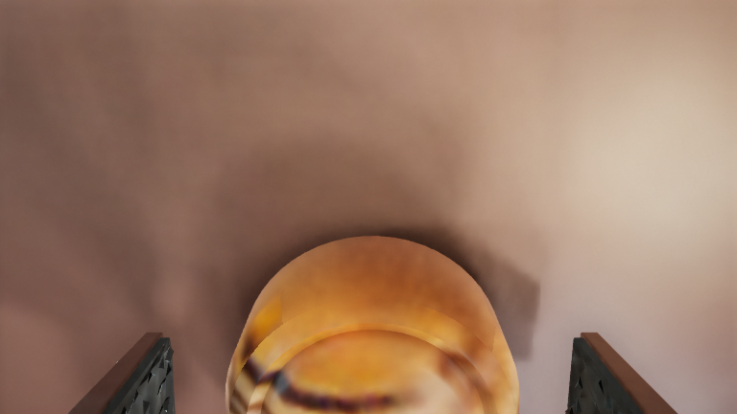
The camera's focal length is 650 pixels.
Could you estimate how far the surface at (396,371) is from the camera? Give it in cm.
Maybe 13.2cm.
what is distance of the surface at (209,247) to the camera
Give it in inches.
Estimated at 6.6in.
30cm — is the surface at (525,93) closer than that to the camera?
yes
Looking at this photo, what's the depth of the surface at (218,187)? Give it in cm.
It's about 16.3cm away.
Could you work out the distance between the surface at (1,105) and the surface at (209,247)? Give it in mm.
Estimated: 61mm.
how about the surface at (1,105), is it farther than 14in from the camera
no
